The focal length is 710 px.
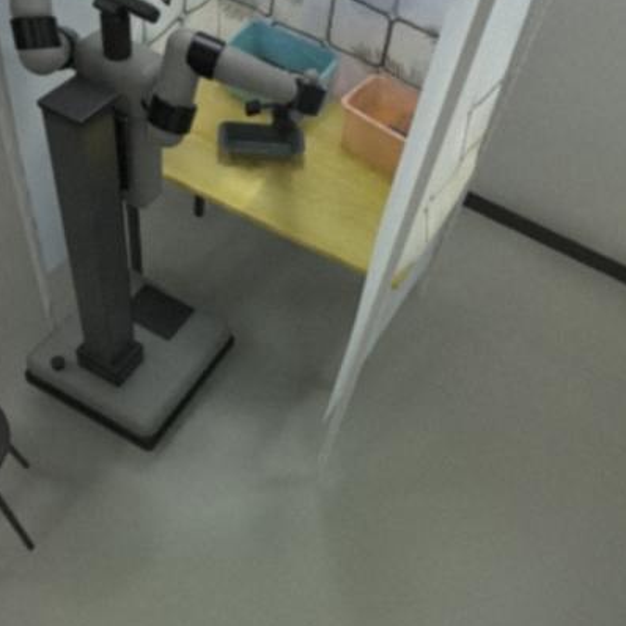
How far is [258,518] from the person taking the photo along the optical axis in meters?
2.263

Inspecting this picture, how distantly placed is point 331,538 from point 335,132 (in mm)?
1274

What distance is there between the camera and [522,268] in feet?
9.944

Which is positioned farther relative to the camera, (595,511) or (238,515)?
(595,511)

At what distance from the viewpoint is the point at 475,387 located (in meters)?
2.643

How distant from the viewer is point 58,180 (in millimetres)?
1605

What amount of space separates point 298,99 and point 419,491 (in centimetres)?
143.1

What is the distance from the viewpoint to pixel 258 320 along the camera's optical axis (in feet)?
8.810

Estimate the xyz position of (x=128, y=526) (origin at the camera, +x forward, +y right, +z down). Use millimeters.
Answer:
(2201, -542, 625)

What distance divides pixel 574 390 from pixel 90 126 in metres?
2.038

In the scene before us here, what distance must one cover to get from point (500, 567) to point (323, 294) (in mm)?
1161

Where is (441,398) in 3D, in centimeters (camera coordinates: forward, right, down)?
(259.5, 47.2, 31.2)

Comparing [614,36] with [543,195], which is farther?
[543,195]

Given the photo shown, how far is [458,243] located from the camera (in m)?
3.063

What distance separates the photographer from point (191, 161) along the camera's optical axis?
2062 mm

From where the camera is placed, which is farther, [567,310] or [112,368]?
[567,310]

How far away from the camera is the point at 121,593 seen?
209.5 cm

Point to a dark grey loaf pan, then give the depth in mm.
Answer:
[265,140], 2147 mm
